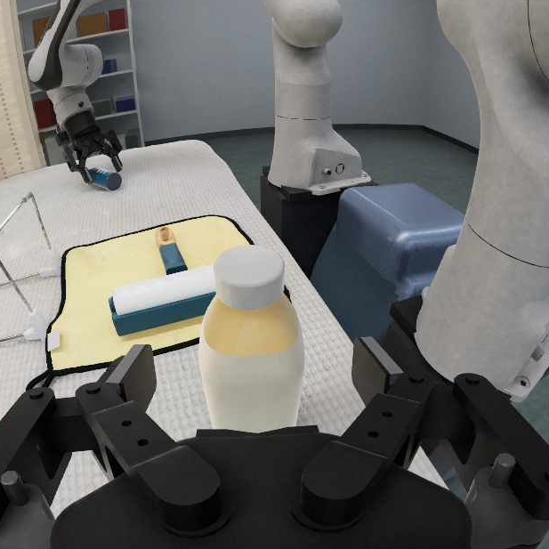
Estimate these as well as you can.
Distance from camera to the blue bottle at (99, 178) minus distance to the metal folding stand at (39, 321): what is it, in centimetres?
37.1
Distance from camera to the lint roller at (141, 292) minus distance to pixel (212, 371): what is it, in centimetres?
16.7
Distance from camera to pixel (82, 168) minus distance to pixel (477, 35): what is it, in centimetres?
47.9
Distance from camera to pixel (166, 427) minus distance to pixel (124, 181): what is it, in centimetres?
-47.8
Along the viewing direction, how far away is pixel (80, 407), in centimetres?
8.7
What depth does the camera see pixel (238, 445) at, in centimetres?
7.6
